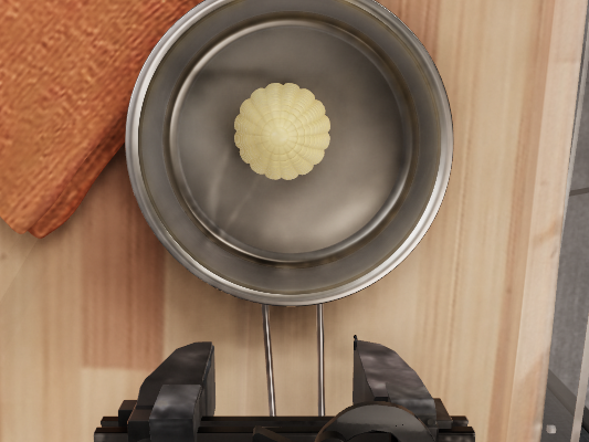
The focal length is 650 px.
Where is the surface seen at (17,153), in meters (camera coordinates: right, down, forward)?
(-0.090, -0.022, 0.208)

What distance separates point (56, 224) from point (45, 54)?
56mm

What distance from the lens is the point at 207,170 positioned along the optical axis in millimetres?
218

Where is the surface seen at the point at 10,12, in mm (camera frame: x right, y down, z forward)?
(-89, -65, 202)

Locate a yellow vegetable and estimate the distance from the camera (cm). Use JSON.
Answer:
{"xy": [281, 139], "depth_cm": 17.6}

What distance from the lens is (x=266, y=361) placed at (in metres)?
0.205

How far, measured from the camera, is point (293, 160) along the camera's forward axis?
18.4 centimetres

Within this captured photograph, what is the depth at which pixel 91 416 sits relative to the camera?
0.775 feet

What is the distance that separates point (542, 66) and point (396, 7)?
52mm

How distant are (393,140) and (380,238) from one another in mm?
33

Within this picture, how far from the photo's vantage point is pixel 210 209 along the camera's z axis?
220mm

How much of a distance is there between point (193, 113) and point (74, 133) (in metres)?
0.039

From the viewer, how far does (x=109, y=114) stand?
0.203 meters

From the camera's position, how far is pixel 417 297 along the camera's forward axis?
22.8 centimetres

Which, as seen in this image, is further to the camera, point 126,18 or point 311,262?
point 311,262

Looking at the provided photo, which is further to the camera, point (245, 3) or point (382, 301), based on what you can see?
point (382, 301)

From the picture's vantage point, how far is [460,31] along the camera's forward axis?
0.212m
